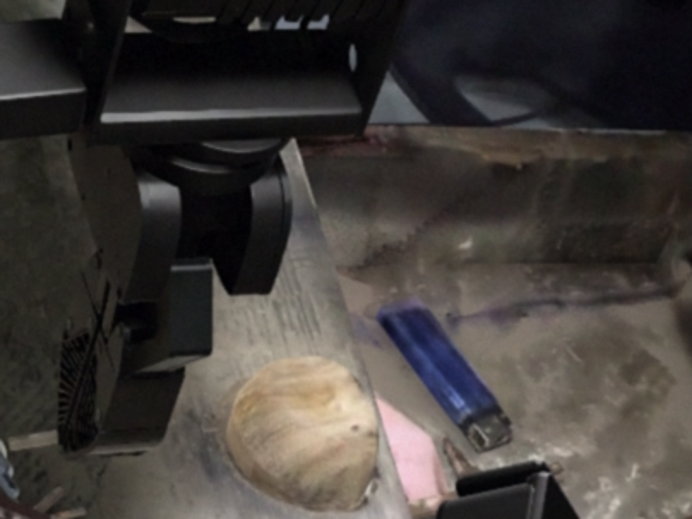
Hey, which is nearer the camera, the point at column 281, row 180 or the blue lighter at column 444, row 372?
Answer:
The point at column 281, row 180
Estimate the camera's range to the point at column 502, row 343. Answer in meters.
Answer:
Approximately 1.39 m
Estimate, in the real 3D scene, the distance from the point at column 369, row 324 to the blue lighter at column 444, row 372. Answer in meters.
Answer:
Approximately 0.05 m
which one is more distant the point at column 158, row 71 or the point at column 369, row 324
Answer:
The point at column 369, row 324
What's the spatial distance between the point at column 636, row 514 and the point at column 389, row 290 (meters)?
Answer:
Approximately 0.16 m
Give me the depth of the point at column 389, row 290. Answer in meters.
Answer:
Approximately 1.39 m
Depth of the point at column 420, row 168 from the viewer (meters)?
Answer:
Approximately 1.36 m
